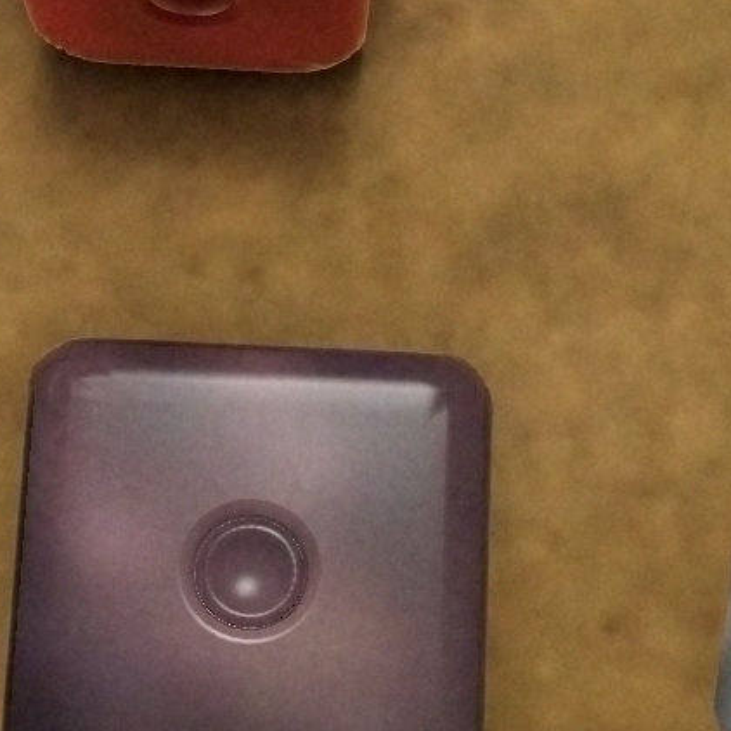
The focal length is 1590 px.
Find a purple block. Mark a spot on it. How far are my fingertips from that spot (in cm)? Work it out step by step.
Where the fingertips would meet: at (244, 616), depth ≈ 11.3 cm
Purple block: at (340, 652), depth ≈ 11.5 cm
Ahead = object depth - fingertip depth = 11.5 - 11.3 = 0.2 cm
Right of the fingertips ≈ 0.7 cm
Down from the fingertips ≈ 0.3 cm
Distance = √(ahead² + right² + down²) = √(0.2² + 0.7² + 0.3²) = 0.8 cm
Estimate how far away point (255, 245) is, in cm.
15.8
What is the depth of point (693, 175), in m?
0.16
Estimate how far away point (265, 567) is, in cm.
11.8
